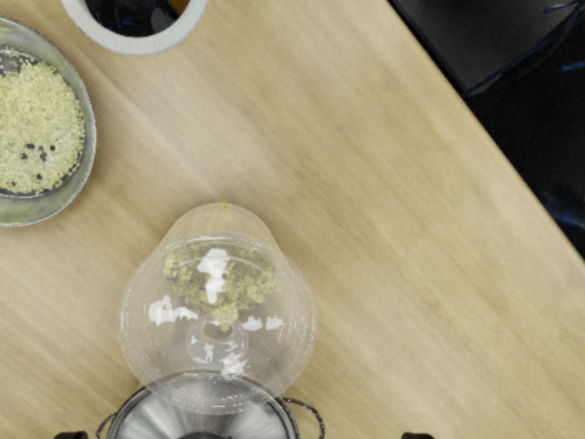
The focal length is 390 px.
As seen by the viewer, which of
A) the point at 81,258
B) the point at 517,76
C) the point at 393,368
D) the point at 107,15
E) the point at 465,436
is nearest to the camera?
the point at 81,258

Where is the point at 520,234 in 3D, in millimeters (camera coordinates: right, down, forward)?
(159, 12, 306)

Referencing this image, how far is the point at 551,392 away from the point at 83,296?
0.374m

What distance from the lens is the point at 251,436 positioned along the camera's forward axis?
0.234 metres

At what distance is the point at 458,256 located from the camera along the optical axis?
302 millimetres

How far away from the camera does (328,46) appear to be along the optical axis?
257 mm

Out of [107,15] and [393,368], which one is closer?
[393,368]

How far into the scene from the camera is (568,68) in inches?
27.98

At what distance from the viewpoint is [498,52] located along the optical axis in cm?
99.1

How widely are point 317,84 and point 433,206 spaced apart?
0.383 ft

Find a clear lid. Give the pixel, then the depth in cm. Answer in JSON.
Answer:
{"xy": [191, 345], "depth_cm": 15.6}

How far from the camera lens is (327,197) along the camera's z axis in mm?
277

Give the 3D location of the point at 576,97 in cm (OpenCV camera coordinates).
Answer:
(68.4, -29.4, 110.5)

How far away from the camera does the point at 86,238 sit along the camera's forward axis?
0.254m

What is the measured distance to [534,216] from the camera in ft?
1.000

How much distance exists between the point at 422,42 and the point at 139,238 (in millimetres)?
953

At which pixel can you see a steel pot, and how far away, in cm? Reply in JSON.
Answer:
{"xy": [313, 410], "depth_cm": 25.8}

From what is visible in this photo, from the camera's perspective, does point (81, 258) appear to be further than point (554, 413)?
No

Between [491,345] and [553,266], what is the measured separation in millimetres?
73
